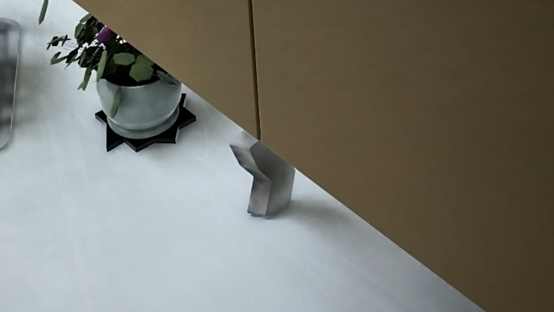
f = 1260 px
Work out how far the small plant seen at (131, 77) is from the spot at (99, 35).
Answer: about 0.08m
camera to the small plant seen at (131, 77) longer than camera to the spot at (151, 41)? Reply YES or NO.
Answer: YES
When you look at this picture and think about how far things are from the camera, which would you say is nearer, the spot at (469, 114) or the spot at (281, 192)?
Answer: the spot at (469, 114)
how much deeper in the frame is the spot at (130, 45) than the spot at (341, 134)
Answer: about 0.79m
How much distance separates the camera from the spot at (523, 99)?
Answer: about 0.79m
Looking at this photo, what's the depth of the spot at (99, 35)?
Answer: about 1.71m
